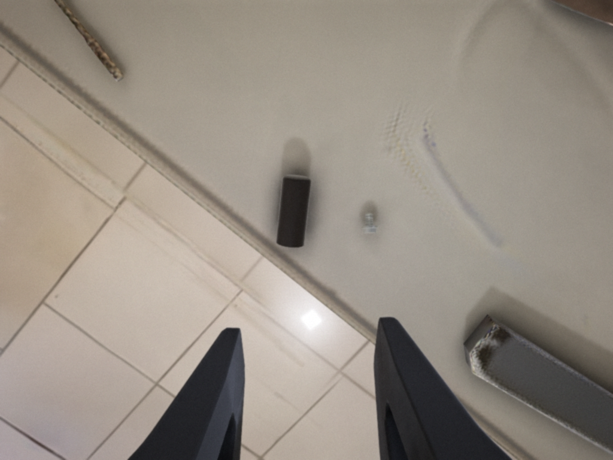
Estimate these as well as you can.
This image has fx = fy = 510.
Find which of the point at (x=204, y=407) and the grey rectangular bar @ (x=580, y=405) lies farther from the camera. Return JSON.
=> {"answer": "grey rectangular bar @ (x=580, y=405)"}
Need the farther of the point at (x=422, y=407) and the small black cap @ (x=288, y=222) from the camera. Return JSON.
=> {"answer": "small black cap @ (x=288, y=222)"}
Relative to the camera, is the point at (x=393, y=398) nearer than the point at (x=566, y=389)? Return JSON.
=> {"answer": true}
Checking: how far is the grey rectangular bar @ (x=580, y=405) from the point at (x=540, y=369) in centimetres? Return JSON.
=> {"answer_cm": 2.2}
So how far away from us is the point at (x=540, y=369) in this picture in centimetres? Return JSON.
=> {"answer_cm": 18.3}
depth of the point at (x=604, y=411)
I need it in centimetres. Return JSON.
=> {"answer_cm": 18.7}
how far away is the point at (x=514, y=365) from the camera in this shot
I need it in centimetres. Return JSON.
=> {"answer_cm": 18.3}
